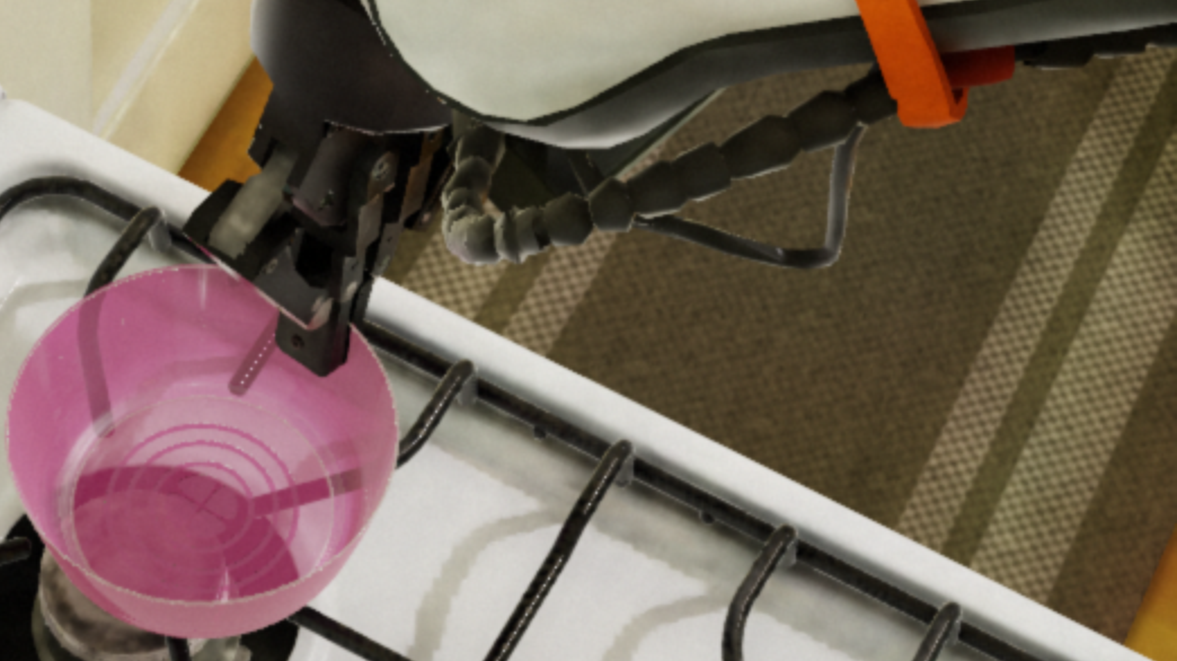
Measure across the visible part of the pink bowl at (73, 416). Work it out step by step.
Physical size ≈ 11.8 cm
Opposite edges: (16, 376), (367, 527)
Size in pixels = √((367 − 16)² + (527 − 376)²) = 382 px
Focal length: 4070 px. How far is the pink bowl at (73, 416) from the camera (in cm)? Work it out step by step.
Depth = focal length × physical size / size in pixels = 4070 × 11.8 / 382 = 125.7 cm
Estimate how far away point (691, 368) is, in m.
2.40
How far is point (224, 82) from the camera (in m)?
2.46
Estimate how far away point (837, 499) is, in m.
2.36
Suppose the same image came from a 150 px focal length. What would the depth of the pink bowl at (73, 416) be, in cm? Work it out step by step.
Depth = focal length × physical size / size in pixels = 150 × 11.8 / 382 = 4.6 cm
